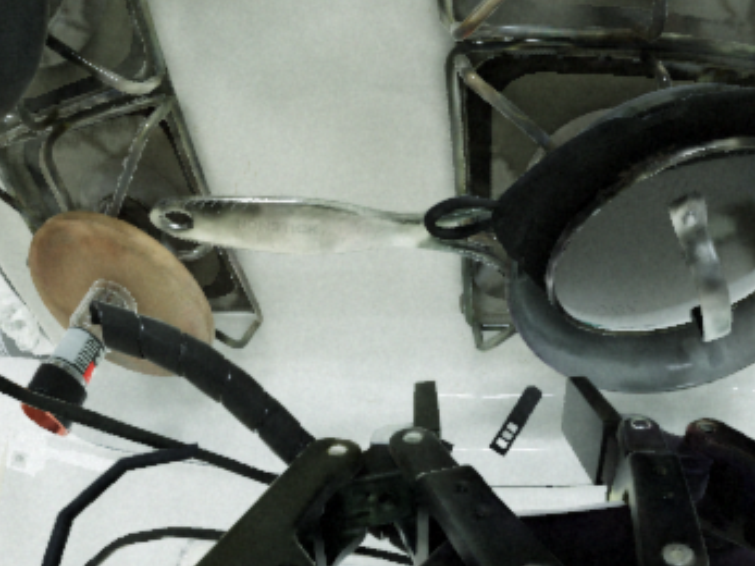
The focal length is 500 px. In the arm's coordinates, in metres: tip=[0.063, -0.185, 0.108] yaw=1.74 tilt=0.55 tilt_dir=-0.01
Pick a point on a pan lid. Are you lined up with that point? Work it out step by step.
Pan lid: pixel (636, 227)
Spot straight below the gripper: (488, 147)
Error right in the picture ~ 0.062 m
Error up in the picture ~ 0.023 m, ignoring height (the point only appears below the landing spot because of the viewpoint)
Picture right, in the arm's axes = (cos(yaw), sin(yaw)) = (cos(1.74), sin(1.74)) = (-0.168, 0.986)
Picture up, in the arm's axes = (-sin(yaw), cos(yaw)) = (-0.986, -0.168)
Move = error right * picture right + error up * picture up = 0.062 * (-0.168, 0.986) + 0.023 * (-0.986, -0.168) = (-0.033, 0.057) m
New position = tip + move = (0.063, -0.185) + (-0.033, 0.057) = (0.030, -0.128) m
Length of the move = sqrt((-0.033)**2 + 0.057**2) = 0.066 m
Lined up (within 0.02 m)? 0.066 >= 0.02, so no
